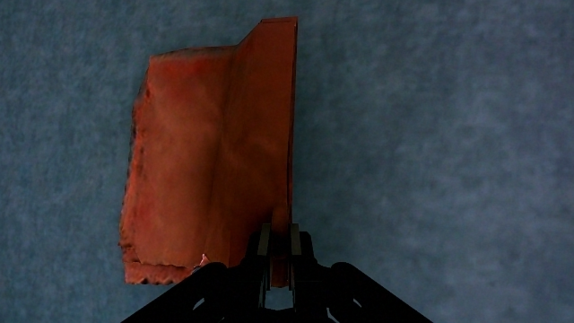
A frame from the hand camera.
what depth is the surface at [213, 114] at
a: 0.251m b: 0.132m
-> a: 0.251m
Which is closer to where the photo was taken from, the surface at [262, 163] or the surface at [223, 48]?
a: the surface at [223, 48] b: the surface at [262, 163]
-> b: the surface at [262, 163]
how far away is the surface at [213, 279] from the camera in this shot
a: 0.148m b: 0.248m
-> a: 0.148m
